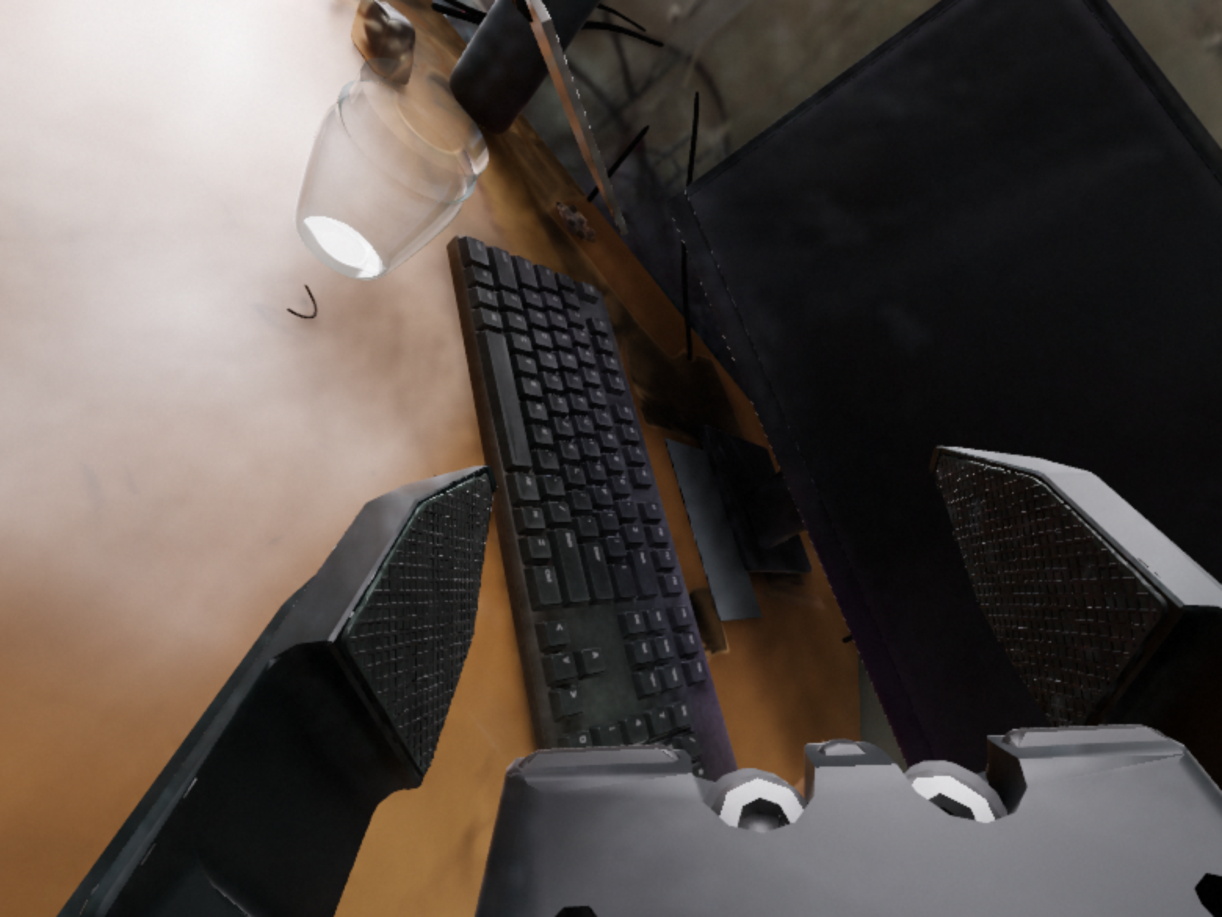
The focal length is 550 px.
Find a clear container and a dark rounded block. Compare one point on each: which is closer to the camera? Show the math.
Clear container: pixel (376, 171), depth ~ 27.1 cm
Dark rounded block: pixel (373, 28), depth ~ 42.1 cm
Compare the depths: 27.1 < 42.1
Closer: clear container
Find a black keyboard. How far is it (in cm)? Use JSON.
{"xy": [635, 634], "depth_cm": 34.6}
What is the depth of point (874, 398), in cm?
39.9
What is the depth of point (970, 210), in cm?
38.2
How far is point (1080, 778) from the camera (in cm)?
2.6
